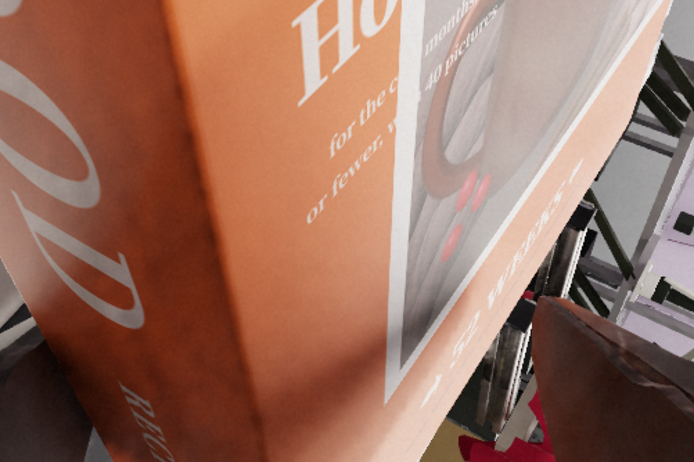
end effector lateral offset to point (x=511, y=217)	39 mm to the right
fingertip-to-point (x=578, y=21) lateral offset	46 mm to the right
